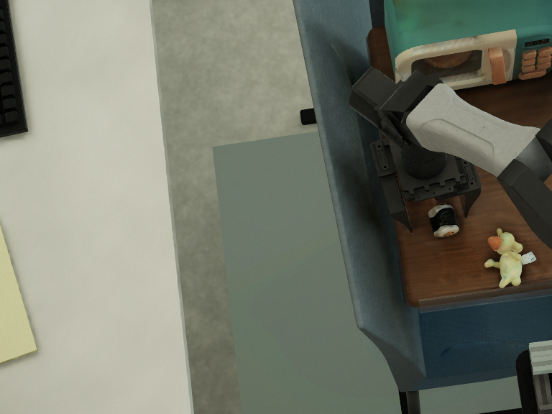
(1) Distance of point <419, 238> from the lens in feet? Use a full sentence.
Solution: From the lens, point <419, 238> is about 7.3 ft away.
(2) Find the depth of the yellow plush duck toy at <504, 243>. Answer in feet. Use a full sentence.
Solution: The estimated depth of the yellow plush duck toy at <504, 243> from the camera is 7.2 ft.
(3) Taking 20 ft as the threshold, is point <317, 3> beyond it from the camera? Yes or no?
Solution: No.
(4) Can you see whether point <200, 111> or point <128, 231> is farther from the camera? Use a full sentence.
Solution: Depth comparison of point <200, 111> and point <128, 231>: the farther is point <200, 111>.
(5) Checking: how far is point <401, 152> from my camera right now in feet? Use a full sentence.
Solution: Point <401, 152> is at a depth of 6.9 ft.
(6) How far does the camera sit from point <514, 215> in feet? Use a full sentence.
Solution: The image puts point <514, 215> at a depth of 7.3 ft.
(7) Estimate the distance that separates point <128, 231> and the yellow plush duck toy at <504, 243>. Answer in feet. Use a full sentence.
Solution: The 3D distance between point <128, 231> and the yellow plush duck toy at <504, 243> comes to 1.6 ft.
